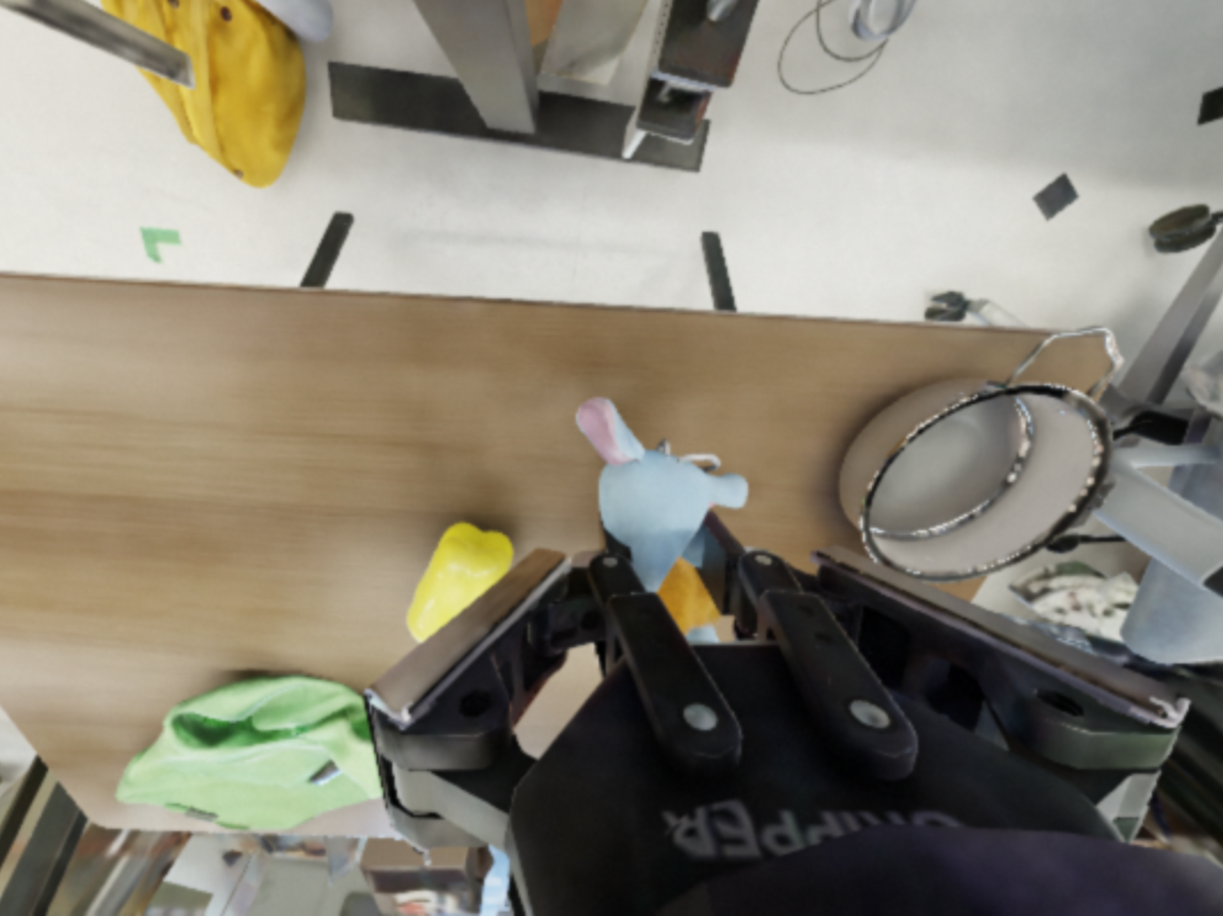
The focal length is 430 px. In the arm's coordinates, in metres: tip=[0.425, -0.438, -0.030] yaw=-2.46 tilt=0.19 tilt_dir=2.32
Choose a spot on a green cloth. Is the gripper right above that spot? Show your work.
Green cloth: at (262, 777)
Going straight down, the gripper lands at: (632, 468)
Offset right in the picture ≈ -0.266 m
Offset up in the picture ≈ -0.247 m
Picture right, in the arm's axes = (cos(yaw), sin(yaw)) = (cos(-2.46), sin(-2.46)) = (-0.777, -0.630)
Picture up, in the arm's axes = (-sin(yaw), cos(yaw)) = (0.630, -0.777)
Move = offset right × picture right + offset up × picture up = -0.266 × (-0.777, -0.630) + (-0.247) × (0.630, -0.777) = (0.051, 0.359) m
Target = tip + move = (0.425, -0.438) + (0.051, 0.359) = (0.476, -0.079) m
Length of the move = √(0.051² + 0.359²) = 0.363 m
Lined up (within 0.02 m)? 0.363 ≥ 0.02, so no
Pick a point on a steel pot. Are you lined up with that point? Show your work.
Steel pot: at (1019, 462)
Going straight down, the gripper lands at: (632, 468)
Offset right in the picture ≈ 0.190 m
Offset up in the picture ≈ -0.001 m
Picture right, in the arm's axes = (cos(yaw), sin(yaw)) = (cos(-2.46), sin(-2.46)) = (-0.777, -0.630)
Picture up, in the arm's axes = (-sin(yaw), cos(yaw)) = (0.630, -0.777)
Move = offset right × picture right + offset up × picture up = 0.190 × (-0.777, -0.630) + (-0.001) × (0.630, -0.777) = (-0.148, -0.119) m
Target = tip + move = (0.425, -0.438) + (-0.148, -0.119) = (0.277, -0.557) m
Length of the move = √((-0.148)² + (-0.119)²) = 0.190 m
Lined up (within 0.02 m)? 0.190 ≥ 0.02, so no
